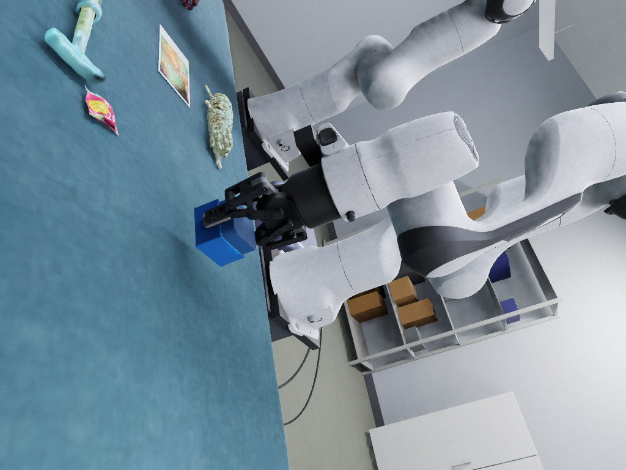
1. Are the camera and the pink candy packet located at (107, 119) separated by more than 30 centimeters? True or false?
True
2. Is pixel (493, 196) in excess of 40 centimeters from the lens? True or false?
True
3. How far off is the photo card located at (177, 72) from the pink candy packet located at (107, 119), in centimetres? Answer in a sentence.
The distance of the pink candy packet located at (107, 119) from the photo card located at (177, 72) is about 33.1 centimeters.
4. For this image, determine the depth of the photo card located at (177, 72). (Unit: centimetres) Answer in a sentence.
The z-distance from the camera to the photo card located at (177, 72) is 88.7 centimeters.
5. Is distance camera to pixel (489, 245) smaller than 30 centimeters? True or false?
False
6. distance from pixel (368, 81) to pixel (469, 41), in centimetres? Answer in a sentence.
Taking depth into account, pixel (368, 81) and pixel (469, 41) are 24.9 centimeters apart.
